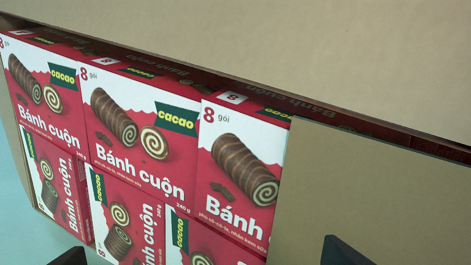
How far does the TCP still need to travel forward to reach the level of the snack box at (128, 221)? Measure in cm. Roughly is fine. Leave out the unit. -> 16
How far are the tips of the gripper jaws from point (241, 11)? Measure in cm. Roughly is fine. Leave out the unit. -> 13
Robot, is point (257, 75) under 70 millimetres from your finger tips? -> Nope.
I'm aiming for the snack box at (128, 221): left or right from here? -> left
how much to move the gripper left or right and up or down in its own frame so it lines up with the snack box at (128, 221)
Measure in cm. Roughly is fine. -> left: 8, down: 12
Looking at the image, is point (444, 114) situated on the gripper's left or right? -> right
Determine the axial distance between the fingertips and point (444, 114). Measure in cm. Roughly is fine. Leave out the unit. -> 5
